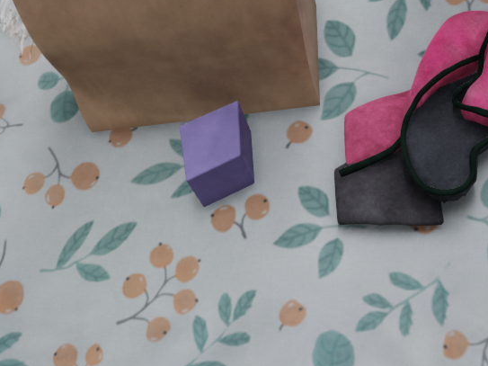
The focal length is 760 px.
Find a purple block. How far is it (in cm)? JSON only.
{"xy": [230, 160], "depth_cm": 59.2}
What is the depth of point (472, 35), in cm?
59.5
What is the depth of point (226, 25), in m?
0.545
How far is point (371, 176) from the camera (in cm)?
59.0
